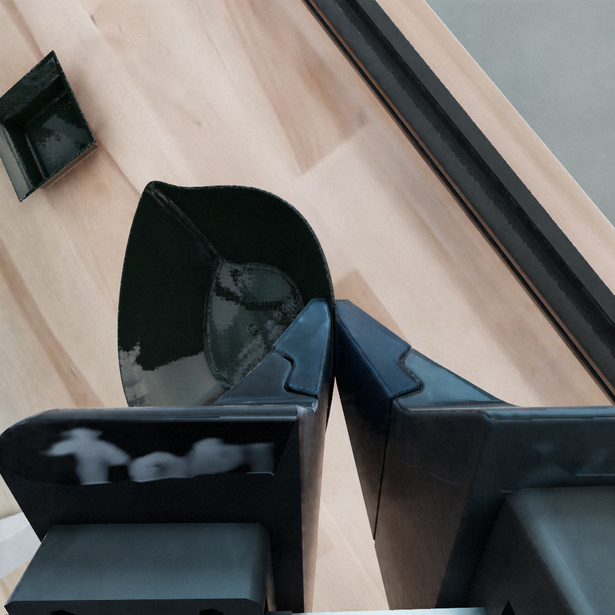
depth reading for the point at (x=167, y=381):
14 cm
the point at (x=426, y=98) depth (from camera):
16 cm
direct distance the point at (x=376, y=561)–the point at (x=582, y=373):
13 cm
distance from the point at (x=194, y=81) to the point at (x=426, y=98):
13 cm
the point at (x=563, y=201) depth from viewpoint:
16 cm
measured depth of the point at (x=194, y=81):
21 cm
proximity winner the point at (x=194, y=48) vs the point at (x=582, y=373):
the point at (x=582, y=373)
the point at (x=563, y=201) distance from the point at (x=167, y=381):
18 cm
